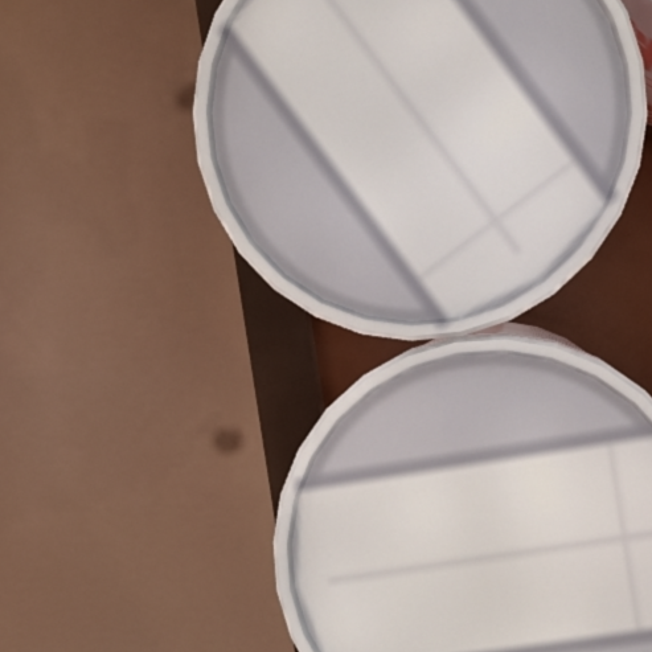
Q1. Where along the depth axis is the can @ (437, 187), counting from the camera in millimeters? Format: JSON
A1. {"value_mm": 197}

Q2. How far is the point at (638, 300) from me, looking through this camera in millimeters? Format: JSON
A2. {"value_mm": 310}

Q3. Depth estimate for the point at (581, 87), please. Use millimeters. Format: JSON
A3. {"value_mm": 194}

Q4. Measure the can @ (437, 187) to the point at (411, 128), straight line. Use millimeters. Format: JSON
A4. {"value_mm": 9}

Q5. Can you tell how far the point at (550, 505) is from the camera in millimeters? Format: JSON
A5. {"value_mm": 196}

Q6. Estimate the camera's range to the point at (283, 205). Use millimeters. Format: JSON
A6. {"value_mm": 200}

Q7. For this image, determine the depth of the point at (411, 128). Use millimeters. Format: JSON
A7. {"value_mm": 197}

